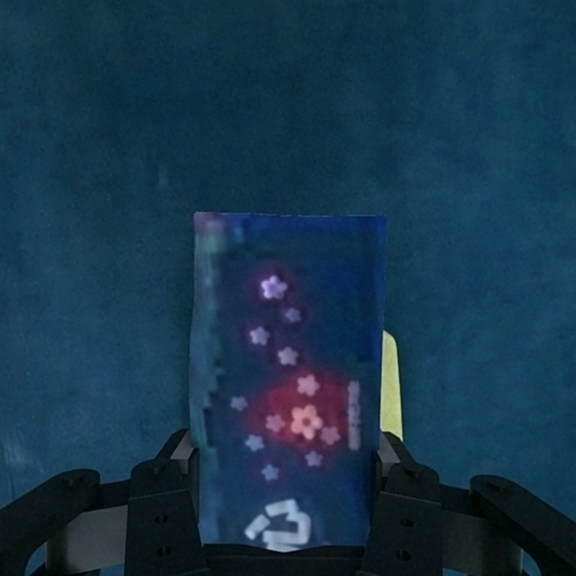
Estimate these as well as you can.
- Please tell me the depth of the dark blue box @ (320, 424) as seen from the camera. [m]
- approx. 0.116 m
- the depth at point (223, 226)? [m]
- approx. 0.114 m
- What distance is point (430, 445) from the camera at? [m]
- approx. 0.215 m
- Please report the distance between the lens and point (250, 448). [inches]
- approx. 4.6 in
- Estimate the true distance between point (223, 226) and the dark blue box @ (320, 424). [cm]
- approx. 6.3 cm
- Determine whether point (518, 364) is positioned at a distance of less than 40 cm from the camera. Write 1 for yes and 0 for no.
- 1
